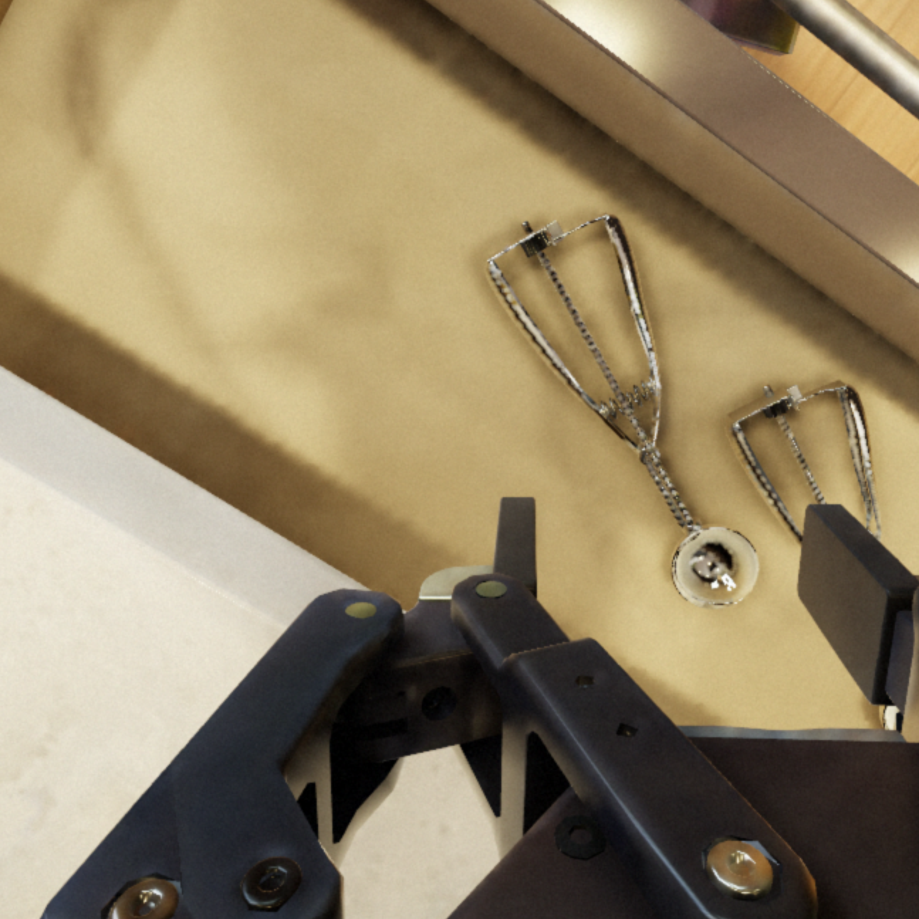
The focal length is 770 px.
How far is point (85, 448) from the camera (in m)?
0.216
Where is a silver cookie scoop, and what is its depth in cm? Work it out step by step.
Location: (698, 567)
Edges: (542, 225), (731, 604)
Span in the image = √((731 - 542)² + (604 - 225)²) = 424 px
Real span ≈ 20.8 cm
Distance from the camera = focal length · real span / span in the image = 770 · 20.8 / 424 = 37.8 cm
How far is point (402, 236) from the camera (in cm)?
36.1
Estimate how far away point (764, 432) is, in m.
0.384
